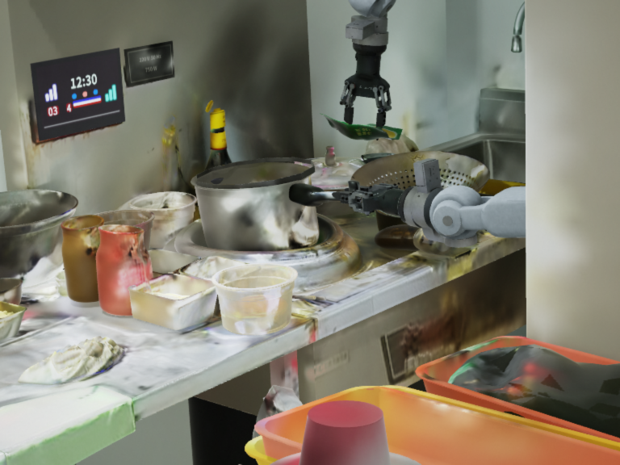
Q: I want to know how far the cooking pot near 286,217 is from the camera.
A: roughly 8.9 feet
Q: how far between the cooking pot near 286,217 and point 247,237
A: roughly 0.3 feet
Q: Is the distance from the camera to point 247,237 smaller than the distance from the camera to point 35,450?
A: no
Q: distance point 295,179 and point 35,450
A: roughly 3.1 feet
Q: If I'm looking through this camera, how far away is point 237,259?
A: roughly 8.8 feet
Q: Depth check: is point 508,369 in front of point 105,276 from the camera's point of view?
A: yes
